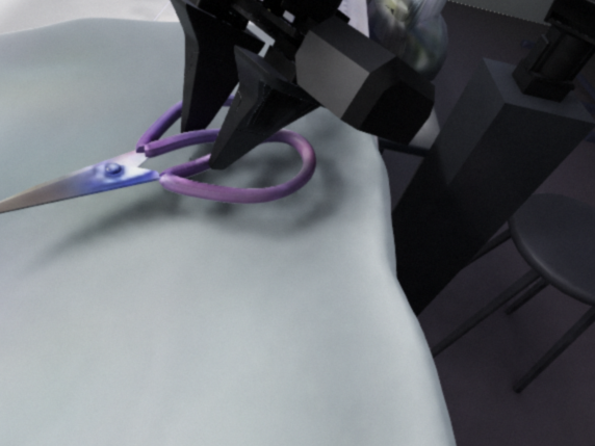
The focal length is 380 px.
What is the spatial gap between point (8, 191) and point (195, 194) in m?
0.111

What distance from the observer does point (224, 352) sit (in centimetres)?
17.6

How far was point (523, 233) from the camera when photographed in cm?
79.4

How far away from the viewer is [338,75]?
0.466 feet

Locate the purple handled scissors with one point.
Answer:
(73, 185)

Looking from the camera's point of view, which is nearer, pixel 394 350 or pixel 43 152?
pixel 394 350

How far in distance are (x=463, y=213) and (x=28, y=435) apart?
2.309ft

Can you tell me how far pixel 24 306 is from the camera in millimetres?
171

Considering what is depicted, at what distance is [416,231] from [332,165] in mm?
513

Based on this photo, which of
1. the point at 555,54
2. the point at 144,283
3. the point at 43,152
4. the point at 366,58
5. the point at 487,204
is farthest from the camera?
the point at 487,204

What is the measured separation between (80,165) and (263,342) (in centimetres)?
16.4

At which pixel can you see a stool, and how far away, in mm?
[580, 272], 745 mm

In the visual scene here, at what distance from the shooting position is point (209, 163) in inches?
8.79

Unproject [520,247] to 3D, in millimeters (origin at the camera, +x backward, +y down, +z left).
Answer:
(-787, 53, -455)

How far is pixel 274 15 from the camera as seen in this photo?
0.175 meters

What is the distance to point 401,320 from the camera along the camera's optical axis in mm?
209

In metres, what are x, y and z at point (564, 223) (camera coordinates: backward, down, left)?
(-0.837, 0.002, -0.576)

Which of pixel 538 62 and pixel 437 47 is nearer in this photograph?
pixel 538 62

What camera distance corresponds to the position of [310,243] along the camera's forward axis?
0.233 m
